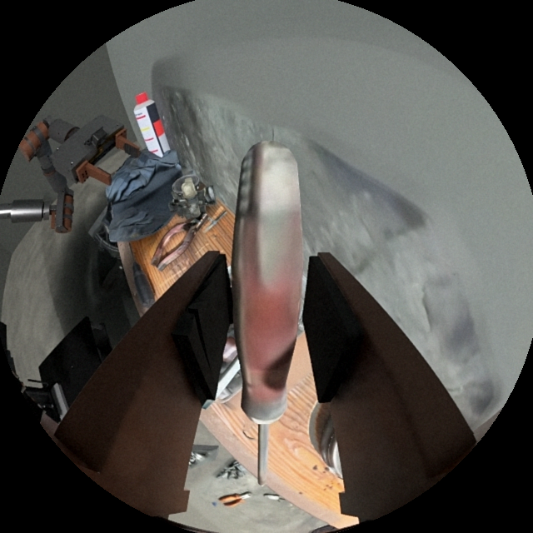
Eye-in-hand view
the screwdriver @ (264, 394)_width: 2.2 centimetres
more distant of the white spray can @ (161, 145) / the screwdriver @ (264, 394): the white spray can
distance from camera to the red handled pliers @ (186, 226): 32.5 centimetres
